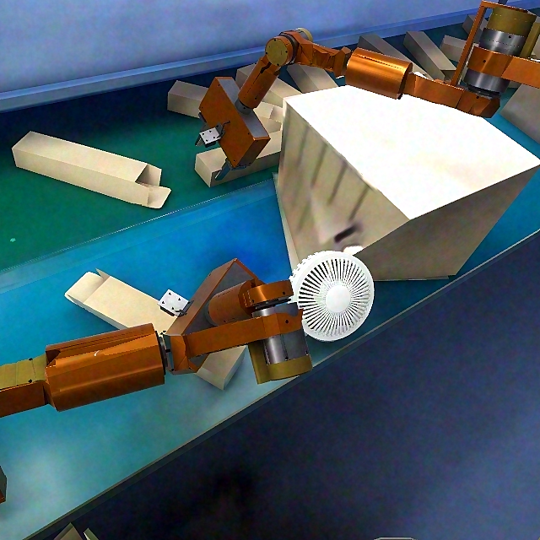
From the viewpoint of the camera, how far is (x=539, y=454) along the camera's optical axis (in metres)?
1.608

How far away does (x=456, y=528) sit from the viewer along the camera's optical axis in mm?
1415

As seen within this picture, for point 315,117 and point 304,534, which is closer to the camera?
point 315,117

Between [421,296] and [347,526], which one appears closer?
[421,296]

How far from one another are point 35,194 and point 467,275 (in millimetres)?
900

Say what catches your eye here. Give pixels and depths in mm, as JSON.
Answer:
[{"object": "cream cardboard box", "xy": [57, 159], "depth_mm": 945}, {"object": "large carton", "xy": [314, 186], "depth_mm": 871}]

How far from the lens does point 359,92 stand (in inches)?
36.26

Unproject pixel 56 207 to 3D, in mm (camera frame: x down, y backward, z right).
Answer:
(-122, -924, -420)

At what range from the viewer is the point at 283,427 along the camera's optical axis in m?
1.531

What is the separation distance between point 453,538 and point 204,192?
1247mm

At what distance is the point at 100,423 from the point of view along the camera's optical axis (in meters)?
0.669

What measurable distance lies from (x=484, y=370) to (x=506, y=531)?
55.6cm

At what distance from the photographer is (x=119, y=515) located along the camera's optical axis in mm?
1300

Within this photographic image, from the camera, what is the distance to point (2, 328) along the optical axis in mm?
737

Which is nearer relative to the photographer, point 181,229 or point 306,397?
point 181,229

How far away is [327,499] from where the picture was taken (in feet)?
4.631

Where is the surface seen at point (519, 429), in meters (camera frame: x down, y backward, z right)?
(0.563, -1.658, 0.882)

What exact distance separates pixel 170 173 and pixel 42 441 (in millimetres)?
607
